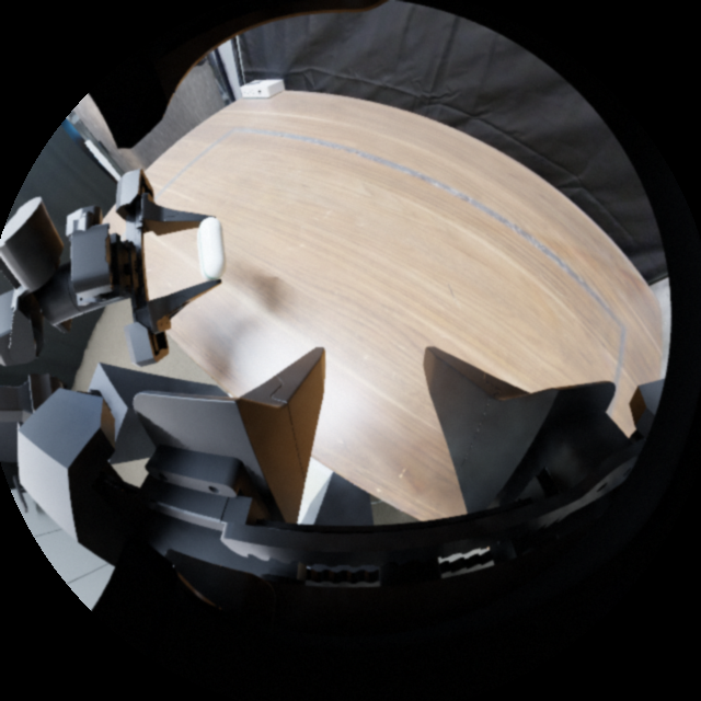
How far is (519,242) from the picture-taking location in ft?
1.111

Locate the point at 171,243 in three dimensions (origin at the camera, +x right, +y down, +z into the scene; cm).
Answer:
(-33.1, -19.7, 35.8)

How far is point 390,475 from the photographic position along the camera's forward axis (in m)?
0.276

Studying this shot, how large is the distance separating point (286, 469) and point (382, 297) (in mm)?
285

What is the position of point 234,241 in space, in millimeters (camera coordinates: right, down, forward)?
(-184, -173, 349)

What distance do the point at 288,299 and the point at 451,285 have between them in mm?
223

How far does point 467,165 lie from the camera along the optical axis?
0.379 meters

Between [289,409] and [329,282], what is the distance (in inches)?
11.22

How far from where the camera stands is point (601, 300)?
315 mm

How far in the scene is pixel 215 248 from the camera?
185 millimetres

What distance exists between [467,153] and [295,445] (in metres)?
0.614

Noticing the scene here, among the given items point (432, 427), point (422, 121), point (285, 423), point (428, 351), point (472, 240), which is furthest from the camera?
point (422, 121)

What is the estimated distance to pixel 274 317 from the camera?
320mm

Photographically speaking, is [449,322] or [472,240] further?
[472,240]

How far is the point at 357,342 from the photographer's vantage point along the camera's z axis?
0.310 metres

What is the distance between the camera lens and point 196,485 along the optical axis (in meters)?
0.040

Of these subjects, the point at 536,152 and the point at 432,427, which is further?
the point at 536,152
